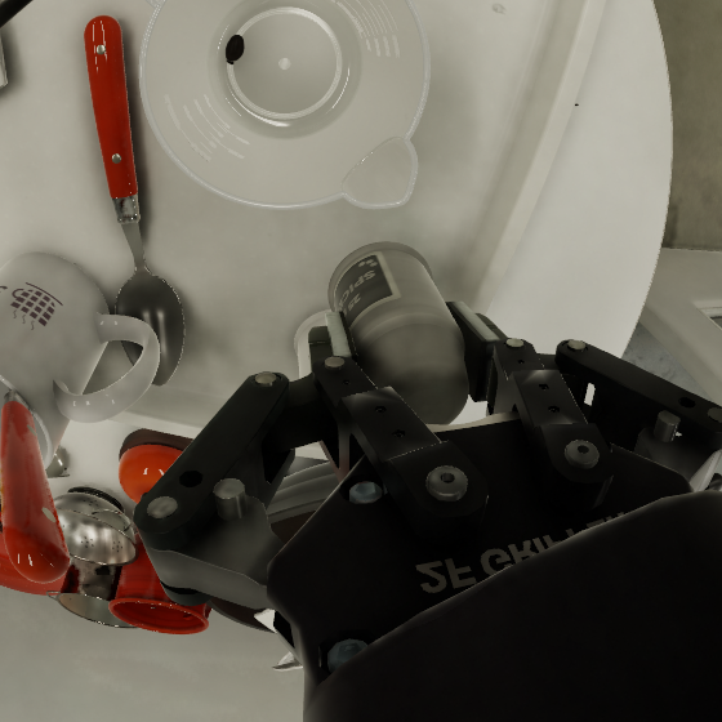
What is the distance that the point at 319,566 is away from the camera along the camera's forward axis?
0.222 ft

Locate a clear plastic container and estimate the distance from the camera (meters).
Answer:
[294, 148], 0.171 meters

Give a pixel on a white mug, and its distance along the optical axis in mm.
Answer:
[38, 355], 161 mm

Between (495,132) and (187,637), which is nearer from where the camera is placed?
(495,132)

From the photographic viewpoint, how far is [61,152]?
0.171 m

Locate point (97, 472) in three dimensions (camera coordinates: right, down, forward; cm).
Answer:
(-21.0, 10.1, 32.6)

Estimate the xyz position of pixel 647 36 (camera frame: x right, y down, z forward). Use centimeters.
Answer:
(17.4, -17.0, 17.8)

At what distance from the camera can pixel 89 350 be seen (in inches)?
7.99

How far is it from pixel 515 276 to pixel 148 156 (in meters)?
0.214

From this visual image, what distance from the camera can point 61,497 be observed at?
1.019 feet

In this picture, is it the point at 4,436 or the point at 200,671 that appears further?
the point at 200,671

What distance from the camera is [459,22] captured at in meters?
0.164

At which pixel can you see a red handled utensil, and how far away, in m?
[26, 500], 0.085 m

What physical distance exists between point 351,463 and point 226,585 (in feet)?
0.132

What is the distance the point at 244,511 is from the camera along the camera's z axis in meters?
0.082

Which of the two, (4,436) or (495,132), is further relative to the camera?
(495,132)

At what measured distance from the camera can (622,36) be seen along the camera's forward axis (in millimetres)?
178

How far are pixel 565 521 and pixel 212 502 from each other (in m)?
0.063

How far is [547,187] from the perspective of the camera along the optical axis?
9.02 inches

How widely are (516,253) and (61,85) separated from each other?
0.853 ft
